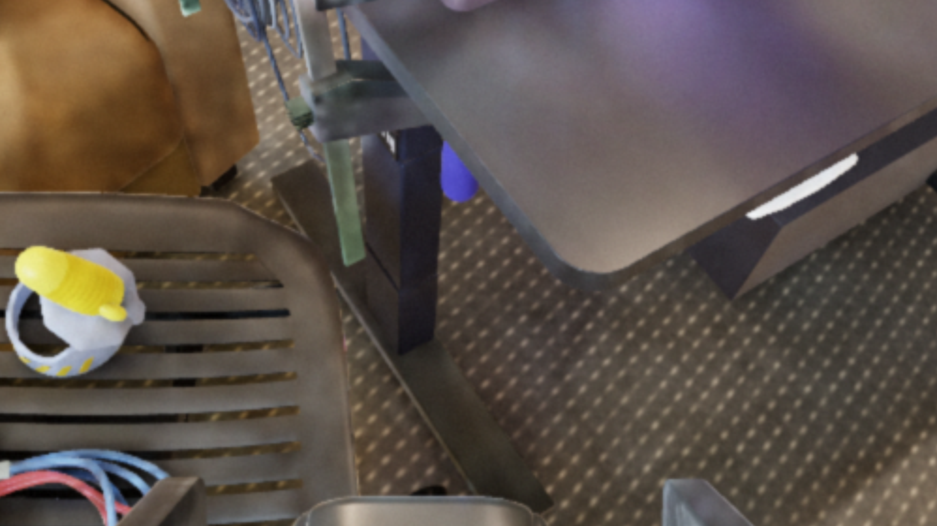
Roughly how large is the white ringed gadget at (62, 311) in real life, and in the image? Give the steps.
Actual span ≈ 9.9 cm
Endpoints: (7, 309), (144, 314)
Span in pixels = √((144 − 7)² + (314 − 309)²) = 137 px
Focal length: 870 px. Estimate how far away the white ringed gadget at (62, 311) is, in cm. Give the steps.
Distance = focal length × actual span / span in pixels = 870 × 9.9 / 137 = 62.9 cm
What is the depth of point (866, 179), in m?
1.042
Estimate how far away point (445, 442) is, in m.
0.991
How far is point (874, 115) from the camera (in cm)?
41.6
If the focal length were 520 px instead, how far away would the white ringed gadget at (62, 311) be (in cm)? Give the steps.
Distance = focal length × actual span / span in pixels = 520 × 9.9 / 137 = 37.6 cm
